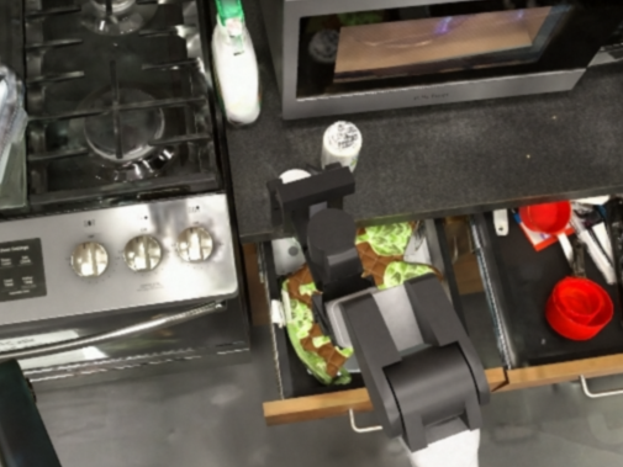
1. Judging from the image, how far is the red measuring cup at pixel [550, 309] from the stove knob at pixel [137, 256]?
about 62.3 centimeters
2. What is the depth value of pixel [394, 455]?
about 179.1 centimeters
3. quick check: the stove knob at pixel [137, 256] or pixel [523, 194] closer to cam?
the stove knob at pixel [137, 256]
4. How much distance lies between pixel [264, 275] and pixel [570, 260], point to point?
about 48.2 centimeters
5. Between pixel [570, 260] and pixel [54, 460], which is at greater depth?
pixel [570, 260]
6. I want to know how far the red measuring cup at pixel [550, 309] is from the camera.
about 113.9 centimeters
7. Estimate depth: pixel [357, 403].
about 104.5 centimeters
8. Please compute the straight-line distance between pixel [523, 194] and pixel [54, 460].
about 79.1 centimeters
